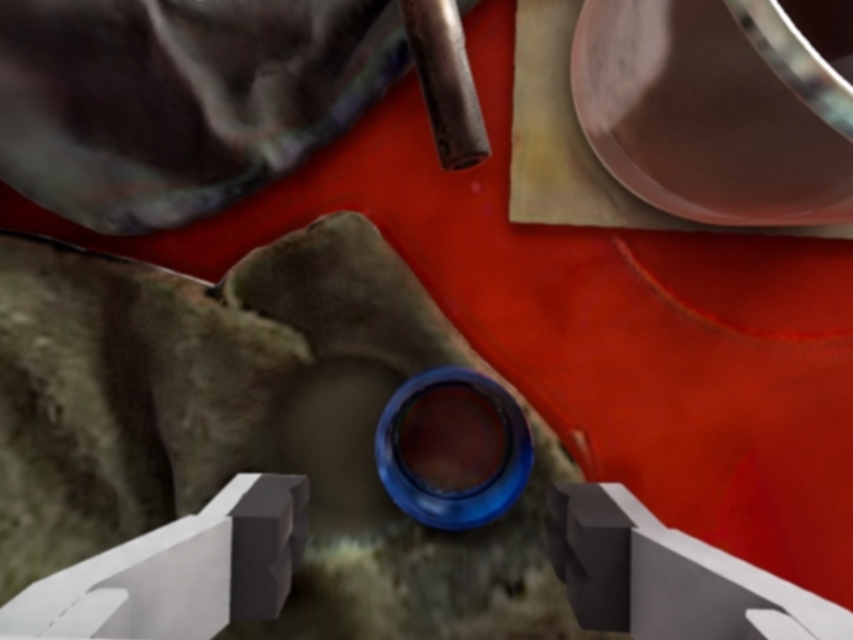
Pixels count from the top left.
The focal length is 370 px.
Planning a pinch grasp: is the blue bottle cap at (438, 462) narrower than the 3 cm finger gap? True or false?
false
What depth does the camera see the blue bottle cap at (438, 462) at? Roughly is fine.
About 0.10 m.
